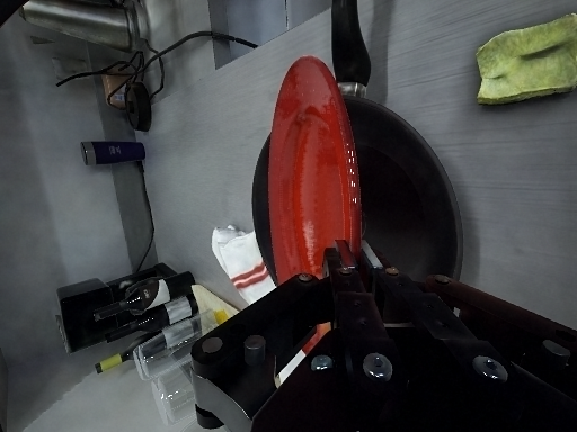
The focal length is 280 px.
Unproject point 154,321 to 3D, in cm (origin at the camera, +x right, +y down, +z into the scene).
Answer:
(-39.5, 31.2, 83.9)

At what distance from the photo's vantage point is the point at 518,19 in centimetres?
22.9

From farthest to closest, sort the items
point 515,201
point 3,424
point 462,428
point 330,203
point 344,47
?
1. point 3,424
2. point 344,47
3. point 515,201
4. point 330,203
5. point 462,428

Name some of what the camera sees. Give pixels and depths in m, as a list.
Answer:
- dark blue flask [105, 156]: 0.937 m
- yellow green sponge [504, 75]: 0.231 m
- wine bottle [158, 322]: 0.844 m
- red round dish [323, 181]: 0.238 m

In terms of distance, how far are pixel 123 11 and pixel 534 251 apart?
1.046 metres

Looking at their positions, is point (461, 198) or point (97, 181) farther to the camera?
point (97, 181)

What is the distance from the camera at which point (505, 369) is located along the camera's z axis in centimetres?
6.7

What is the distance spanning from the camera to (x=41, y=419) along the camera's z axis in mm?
734

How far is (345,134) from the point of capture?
5.82 inches

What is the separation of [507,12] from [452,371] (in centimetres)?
29.7

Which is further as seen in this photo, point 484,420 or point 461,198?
point 461,198

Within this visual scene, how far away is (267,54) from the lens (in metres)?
0.453

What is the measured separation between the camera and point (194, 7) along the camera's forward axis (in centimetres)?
58.7

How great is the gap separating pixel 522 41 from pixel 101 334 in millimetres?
1104

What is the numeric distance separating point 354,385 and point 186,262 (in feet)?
3.083

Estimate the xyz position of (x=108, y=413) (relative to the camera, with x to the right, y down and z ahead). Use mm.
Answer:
(-468, 515, 738)

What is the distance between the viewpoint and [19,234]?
2.969ft

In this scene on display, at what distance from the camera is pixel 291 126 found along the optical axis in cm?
29.5
